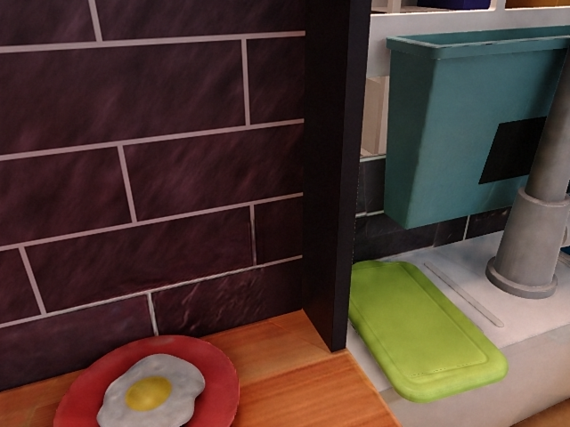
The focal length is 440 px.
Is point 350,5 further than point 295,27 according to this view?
No

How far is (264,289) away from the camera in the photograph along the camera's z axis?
0.30 m

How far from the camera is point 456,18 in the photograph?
0.974ft

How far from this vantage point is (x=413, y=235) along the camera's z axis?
374 mm

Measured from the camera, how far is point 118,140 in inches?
8.64

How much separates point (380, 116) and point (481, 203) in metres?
1.29

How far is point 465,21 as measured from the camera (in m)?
0.30

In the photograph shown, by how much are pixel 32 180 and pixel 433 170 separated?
0.24 m

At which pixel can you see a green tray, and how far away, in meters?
(402,330), 0.285 meters

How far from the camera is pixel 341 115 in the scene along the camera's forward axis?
21.1cm

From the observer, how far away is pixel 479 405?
308 millimetres

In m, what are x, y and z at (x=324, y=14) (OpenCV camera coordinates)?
(0.019, -0.094, 0.209)

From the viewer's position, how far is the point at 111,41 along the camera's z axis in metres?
0.20

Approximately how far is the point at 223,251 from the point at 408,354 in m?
0.13

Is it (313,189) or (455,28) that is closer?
(313,189)

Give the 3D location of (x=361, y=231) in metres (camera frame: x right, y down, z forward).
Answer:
(0.060, 0.014, 0.350)

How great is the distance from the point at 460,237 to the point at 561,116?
0.472 ft
